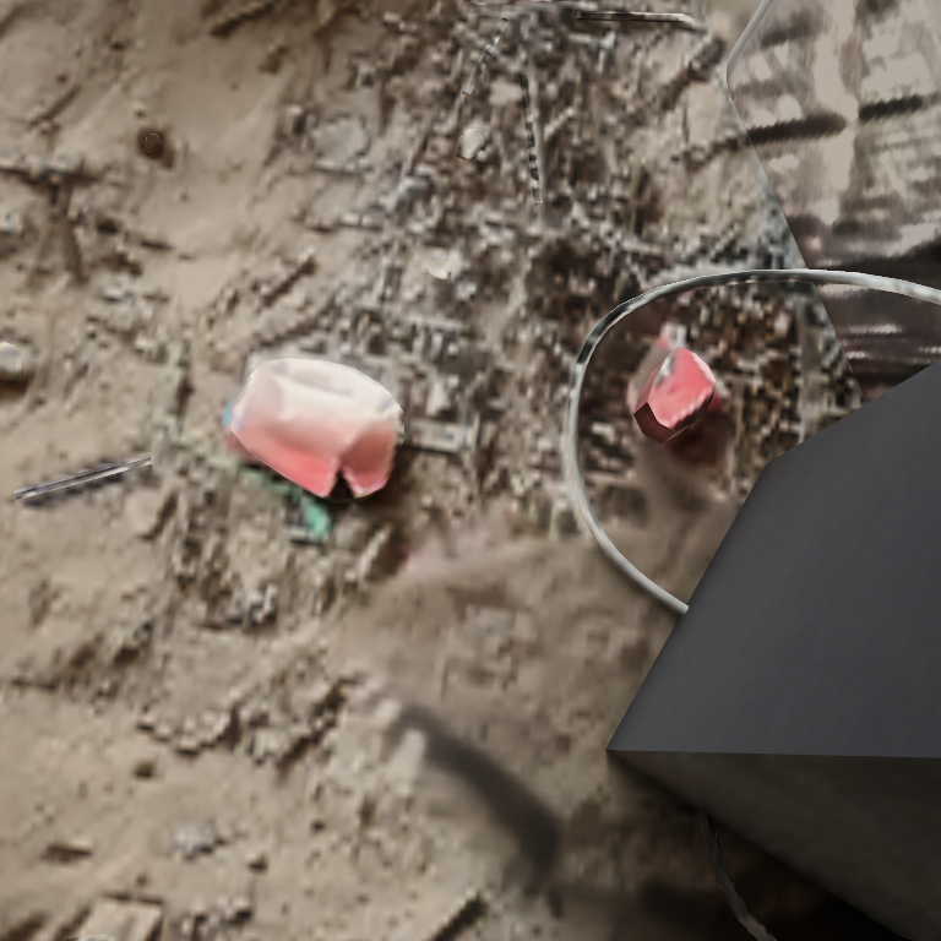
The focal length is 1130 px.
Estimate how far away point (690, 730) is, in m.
0.367
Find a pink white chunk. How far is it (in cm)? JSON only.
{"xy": [316, 402], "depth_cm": 46.1}
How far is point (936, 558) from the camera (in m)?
0.270
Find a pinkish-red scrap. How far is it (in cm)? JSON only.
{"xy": [668, 390], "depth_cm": 46.3}
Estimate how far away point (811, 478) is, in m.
0.408
